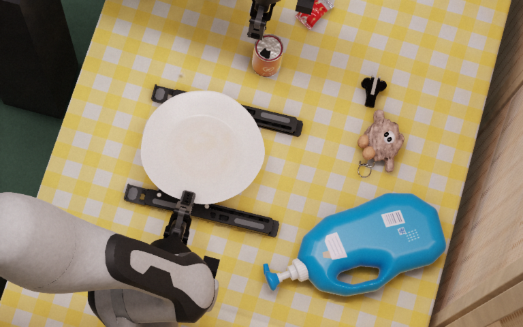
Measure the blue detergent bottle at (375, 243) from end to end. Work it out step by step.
Physical size ≈ 23.9 cm
Edge pixels: (307, 270), (439, 219)
Size in pixels = √((439 − 307)² + (270 − 219)²) = 142 px
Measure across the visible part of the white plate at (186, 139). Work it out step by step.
Physical size ≈ 20.7 cm
Edge pixels: (143, 131), (262, 162)
Size in pixels = √((262 − 143)² + (162 − 131)²) = 123 px
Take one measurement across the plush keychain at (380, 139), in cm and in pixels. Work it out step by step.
Physical size ≈ 10.5 cm
Edge pixels: (368, 176), (388, 119)
Size in pixels = √((388 − 368)² + (176 − 119)²) = 60 px
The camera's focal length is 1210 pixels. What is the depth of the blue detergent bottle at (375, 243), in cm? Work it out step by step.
Depth = focal length × physical size ÷ size in pixels = 1210 × 23.9 ÷ 142 = 203.7 cm
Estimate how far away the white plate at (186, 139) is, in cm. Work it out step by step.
Depth = focal length × physical size ÷ size in pixels = 1210 × 20.7 ÷ 123 = 203.6 cm
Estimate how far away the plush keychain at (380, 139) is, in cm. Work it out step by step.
Depth = focal length × physical size ÷ size in pixels = 1210 × 10.5 ÷ 60 = 211.8 cm
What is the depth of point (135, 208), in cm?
206.9
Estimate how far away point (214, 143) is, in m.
2.05
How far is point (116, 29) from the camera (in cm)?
214.8
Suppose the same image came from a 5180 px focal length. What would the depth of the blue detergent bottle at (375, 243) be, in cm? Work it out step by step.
Depth = focal length × physical size ÷ size in pixels = 5180 × 23.9 ÷ 142 = 871.8 cm
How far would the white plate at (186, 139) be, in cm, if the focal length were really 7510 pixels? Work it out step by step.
Depth = focal length × physical size ÷ size in pixels = 7510 × 20.7 ÷ 123 = 1263.9 cm
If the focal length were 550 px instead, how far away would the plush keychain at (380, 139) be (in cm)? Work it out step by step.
Depth = focal length × physical size ÷ size in pixels = 550 × 10.5 ÷ 60 = 96.2 cm
